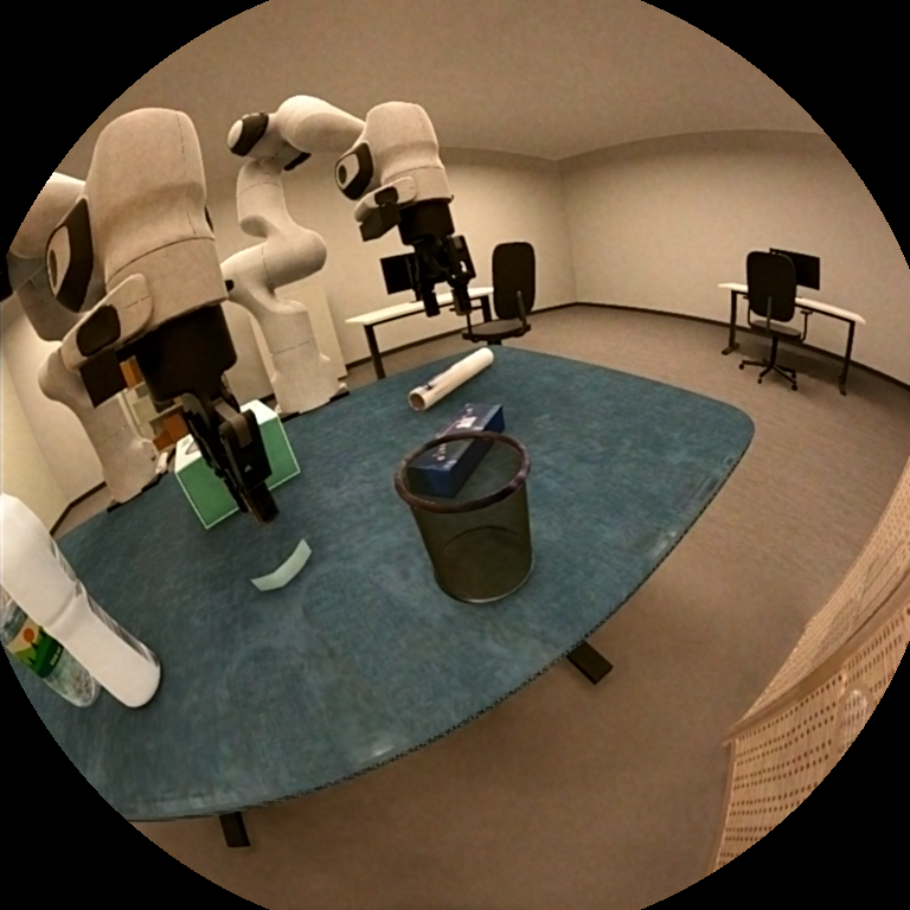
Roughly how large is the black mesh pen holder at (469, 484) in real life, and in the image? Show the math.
True size ≈ 12.8 cm
Edges: (461, 432), (467, 602)
Size in pixels = √((467 − 461)² + (602 − 432)²) = 170 px
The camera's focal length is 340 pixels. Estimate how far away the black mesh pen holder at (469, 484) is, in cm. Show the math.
Distance from the camera = focal length × true size ÷ size in pixels = 340 × 12.8 ÷ 170 = 25.6 cm
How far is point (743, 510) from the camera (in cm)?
106.8
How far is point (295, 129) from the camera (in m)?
0.356
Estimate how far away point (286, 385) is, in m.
0.663
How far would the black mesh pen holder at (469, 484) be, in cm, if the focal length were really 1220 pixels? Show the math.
Distance from the camera = focal length × true size ÷ size in pixels = 1220 × 12.8 ÷ 170 = 91.9 cm
